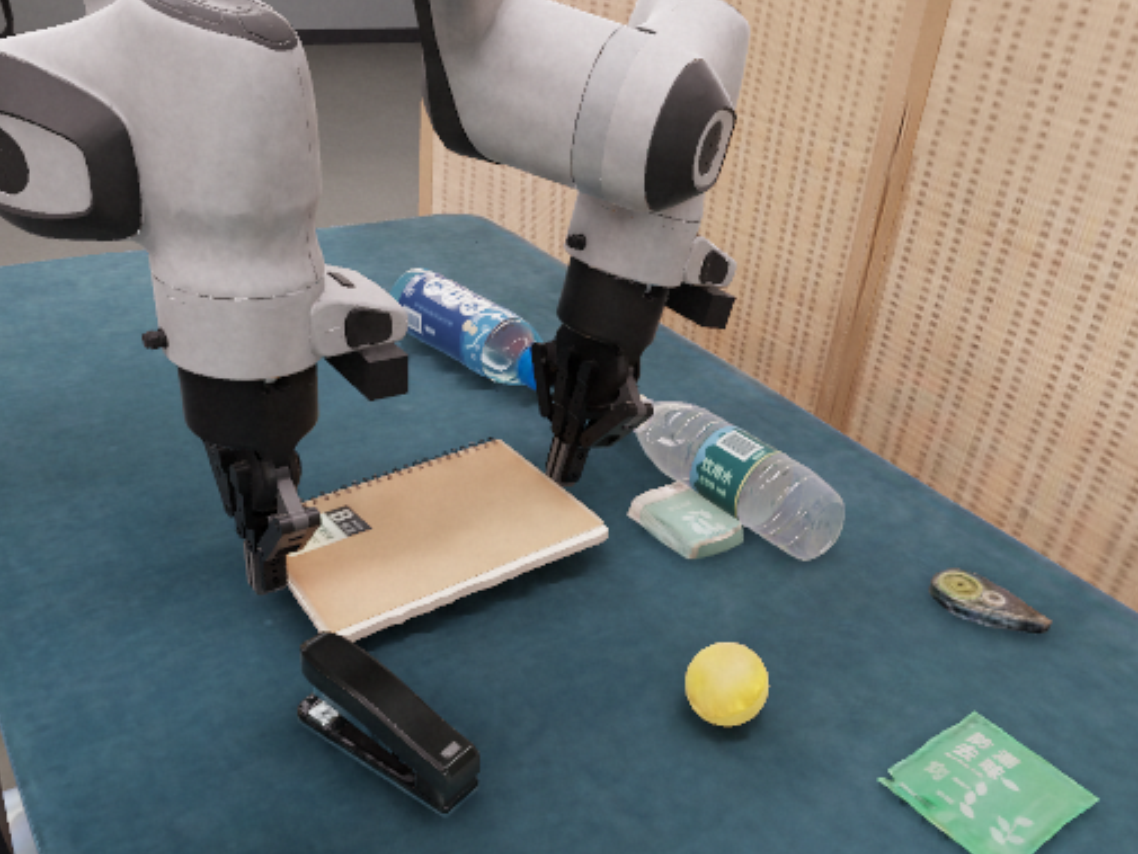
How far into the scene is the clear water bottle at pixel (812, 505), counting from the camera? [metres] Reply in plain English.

It's about 0.740 metres away.

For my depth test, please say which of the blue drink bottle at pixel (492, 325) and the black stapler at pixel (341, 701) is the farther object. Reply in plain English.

The blue drink bottle, I'd say.

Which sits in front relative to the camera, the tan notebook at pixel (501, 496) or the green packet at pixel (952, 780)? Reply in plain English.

The closer one is the green packet.

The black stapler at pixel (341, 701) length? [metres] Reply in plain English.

0.120 metres end to end.

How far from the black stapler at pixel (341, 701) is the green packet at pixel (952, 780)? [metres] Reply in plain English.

0.357 metres or so.

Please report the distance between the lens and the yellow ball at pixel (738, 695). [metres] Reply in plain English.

It's 0.596 metres away.

